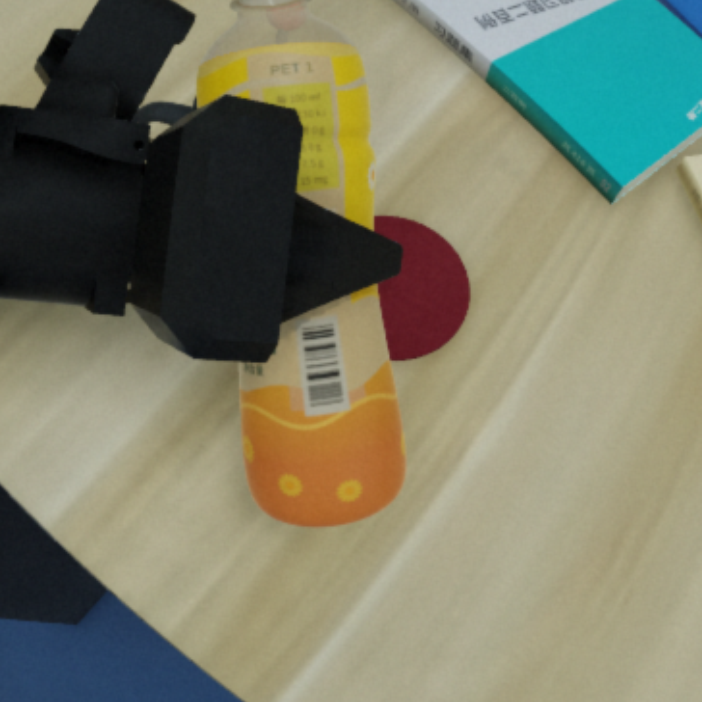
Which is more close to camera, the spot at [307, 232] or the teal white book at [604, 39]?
I'd say the spot at [307, 232].

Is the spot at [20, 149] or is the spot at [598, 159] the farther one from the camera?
The farther one is the spot at [598, 159].

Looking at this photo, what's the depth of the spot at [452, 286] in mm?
It's roughly 391 mm from the lens.

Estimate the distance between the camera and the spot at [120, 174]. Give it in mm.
About 202 mm from the camera.

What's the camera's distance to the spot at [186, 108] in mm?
The depth is 338 mm.

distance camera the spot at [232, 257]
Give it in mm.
Depth: 153 mm.

